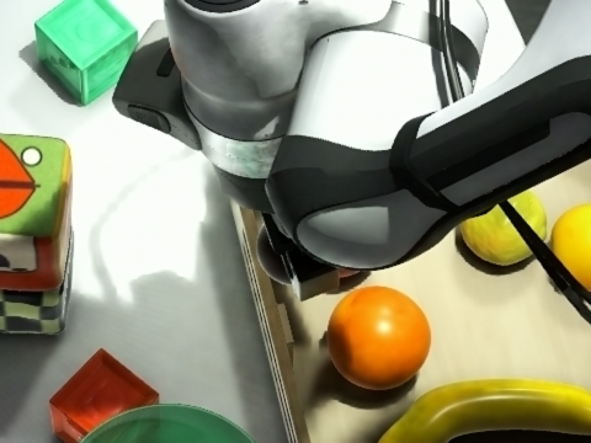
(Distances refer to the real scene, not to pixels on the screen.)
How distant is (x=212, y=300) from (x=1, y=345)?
15.2cm

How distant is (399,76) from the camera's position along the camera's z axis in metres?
1.651

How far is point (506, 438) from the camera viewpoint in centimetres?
209.5

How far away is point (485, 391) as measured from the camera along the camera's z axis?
206.8cm

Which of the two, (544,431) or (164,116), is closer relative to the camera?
(164,116)

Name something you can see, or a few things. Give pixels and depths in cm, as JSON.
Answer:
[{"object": "orange ball", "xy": [377, 346], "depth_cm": 205.3}, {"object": "yellow banana", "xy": [493, 399], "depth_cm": 206.6}, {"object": "colourful picture block", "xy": [9, 195], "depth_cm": 200.7}]

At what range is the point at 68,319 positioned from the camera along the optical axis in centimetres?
213.9

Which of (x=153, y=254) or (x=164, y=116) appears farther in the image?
(x=153, y=254)

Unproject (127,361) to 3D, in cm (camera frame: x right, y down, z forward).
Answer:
(-11.8, 9.8, 212.4)

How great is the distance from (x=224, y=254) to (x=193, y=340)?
2.82 inches

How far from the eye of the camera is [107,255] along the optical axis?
7.096 ft

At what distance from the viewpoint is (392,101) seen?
5.394 ft

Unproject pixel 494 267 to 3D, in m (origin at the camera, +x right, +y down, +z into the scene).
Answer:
(0.142, 0.033, 2.157)

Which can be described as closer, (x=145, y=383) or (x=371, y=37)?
(x=371, y=37)

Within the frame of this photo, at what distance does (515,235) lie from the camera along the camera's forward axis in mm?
2120

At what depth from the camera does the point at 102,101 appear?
2.222 m

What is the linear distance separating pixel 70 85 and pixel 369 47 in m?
0.597

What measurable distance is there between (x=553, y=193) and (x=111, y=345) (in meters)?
0.338
